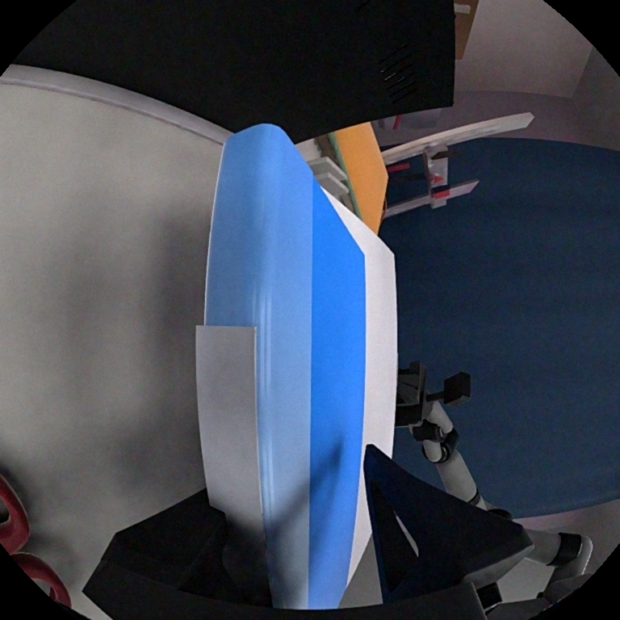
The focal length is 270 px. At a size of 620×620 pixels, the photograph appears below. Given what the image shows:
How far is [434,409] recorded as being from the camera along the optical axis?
15.57 inches

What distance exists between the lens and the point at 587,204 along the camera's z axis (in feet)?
2.563

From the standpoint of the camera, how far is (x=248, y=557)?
0.045 meters

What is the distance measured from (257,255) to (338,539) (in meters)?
0.157

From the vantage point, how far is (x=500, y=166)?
3.217 feet

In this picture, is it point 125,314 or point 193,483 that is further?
point 193,483

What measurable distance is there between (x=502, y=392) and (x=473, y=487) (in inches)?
38.96

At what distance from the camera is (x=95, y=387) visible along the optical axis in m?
0.073

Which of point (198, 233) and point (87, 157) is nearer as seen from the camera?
point (87, 157)

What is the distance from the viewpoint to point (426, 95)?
0.110 m

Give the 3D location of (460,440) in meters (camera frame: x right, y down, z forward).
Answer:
(0.855, 0.740, 1.225)

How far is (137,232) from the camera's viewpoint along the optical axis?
0.301ft

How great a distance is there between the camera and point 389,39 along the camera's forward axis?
0.067 meters

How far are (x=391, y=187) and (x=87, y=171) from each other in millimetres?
1427

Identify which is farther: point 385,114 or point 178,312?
point 385,114

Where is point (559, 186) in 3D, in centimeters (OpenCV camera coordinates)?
(129.6, -64.5, 84.8)

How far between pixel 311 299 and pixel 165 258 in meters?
0.076
